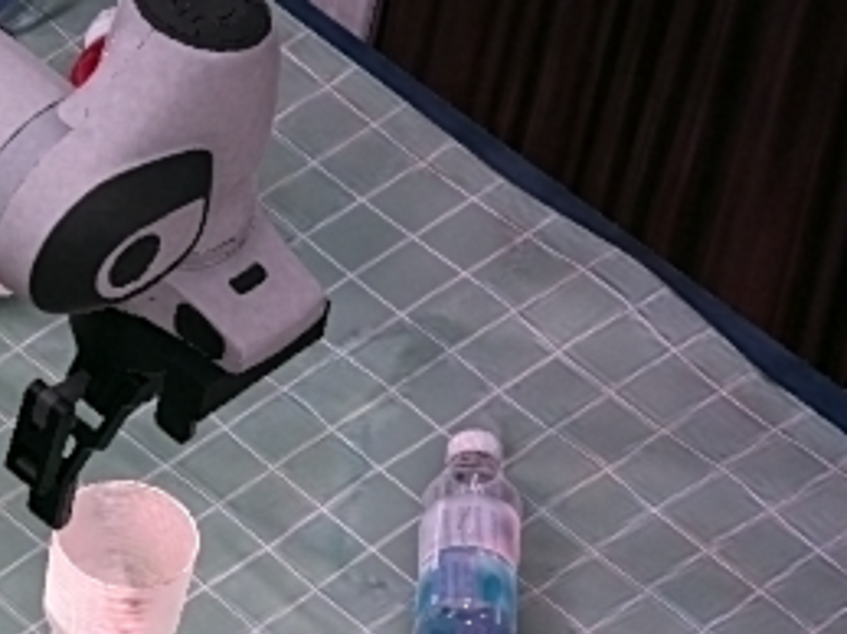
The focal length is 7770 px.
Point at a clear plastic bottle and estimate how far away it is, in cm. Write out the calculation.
Pixel: (479, 567)
Edge pixels: (419, 562), (516, 568)
Size in the image = √((516 − 419)² + (568 − 562)²) = 97 px
True size ≈ 5.3 cm
Depth = focal length × true size / size in the image = 7770 × 5.3 / 97 = 424.5 cm
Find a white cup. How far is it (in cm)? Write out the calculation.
Pixel: (116, 544)
Edge pixels: (46, 588), (179, 623)
Size in the image = √((179 − 46)² + (623 − 588)²) = 138 px
True size ≈ 7.6 cm
Depth = focal length × true size / size in the image = 7770 × 7.6 / 138 = 427.9 cm
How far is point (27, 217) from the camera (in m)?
3.644
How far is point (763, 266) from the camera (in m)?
4.890
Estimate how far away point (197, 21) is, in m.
3.660
